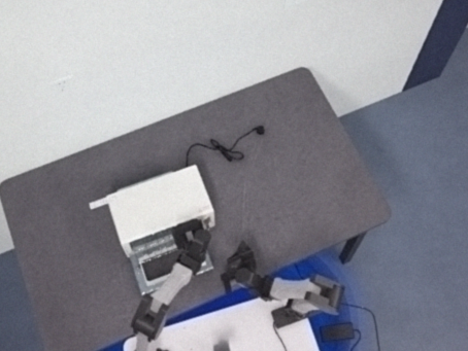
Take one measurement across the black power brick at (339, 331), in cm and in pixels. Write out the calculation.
Actual size ≈ 15.9 cm
Endpoints: (320, 334), (353, 330)
Size in the image = sqrt((353 - 320)^2 + (334 - 330)^2) = 33 px
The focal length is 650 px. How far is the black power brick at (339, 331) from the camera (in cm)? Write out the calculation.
Distance = focal length * actual size / size in the image = 650 * 15.9 / 33 = 313.2 cm
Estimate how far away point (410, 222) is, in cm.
342.6
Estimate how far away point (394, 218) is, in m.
3.436
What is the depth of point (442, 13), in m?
3.157
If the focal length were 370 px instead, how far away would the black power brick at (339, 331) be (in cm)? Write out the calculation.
Distance = focal length * actual size / size in the image = 370 * 15.9 / 33 = 178.3 cm
